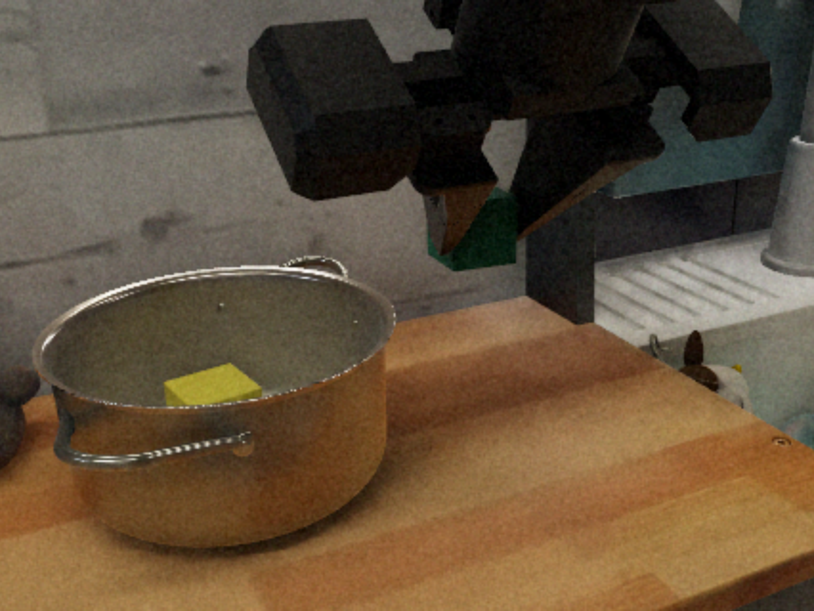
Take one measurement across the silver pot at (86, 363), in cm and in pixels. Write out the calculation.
Physical size ≈ 10.9 cm
Edges: (57, 428), (385, 385)
Apparent size = √((385 − 57)² + (428 − 385)²) = 331 px
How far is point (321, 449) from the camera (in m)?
0.324
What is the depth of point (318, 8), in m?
0.443
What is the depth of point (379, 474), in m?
0.374
